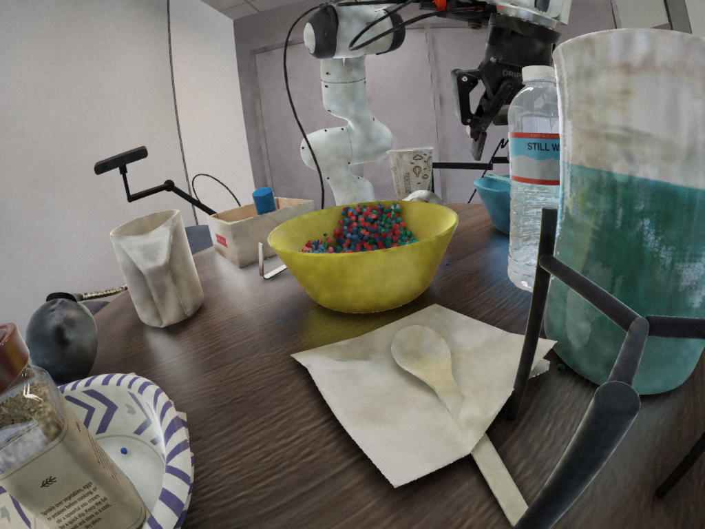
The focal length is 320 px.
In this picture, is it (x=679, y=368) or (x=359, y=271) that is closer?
(x=679, y=368)

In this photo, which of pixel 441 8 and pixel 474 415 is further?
pixel 441 8

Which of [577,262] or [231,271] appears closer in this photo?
[577,262]

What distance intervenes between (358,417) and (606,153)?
181 mm

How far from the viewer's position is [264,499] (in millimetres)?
120

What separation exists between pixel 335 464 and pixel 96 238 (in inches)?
67.52

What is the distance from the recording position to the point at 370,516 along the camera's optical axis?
11.0 centimetres

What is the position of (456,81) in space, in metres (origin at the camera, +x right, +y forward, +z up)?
(0.105, 0.279, 0.185)

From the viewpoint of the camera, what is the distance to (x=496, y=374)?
15.6 centimetres

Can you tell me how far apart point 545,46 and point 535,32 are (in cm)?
1.8

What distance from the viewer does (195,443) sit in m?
0.153

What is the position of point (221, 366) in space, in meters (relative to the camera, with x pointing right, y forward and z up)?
(-0.099, 0.222, -0.077)

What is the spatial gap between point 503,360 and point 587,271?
69 mm

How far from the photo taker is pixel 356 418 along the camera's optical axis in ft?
0.500

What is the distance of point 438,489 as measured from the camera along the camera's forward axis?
11.7 cm

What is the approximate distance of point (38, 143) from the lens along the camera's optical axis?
86.1cm

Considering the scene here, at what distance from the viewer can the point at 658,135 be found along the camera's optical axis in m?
0.086
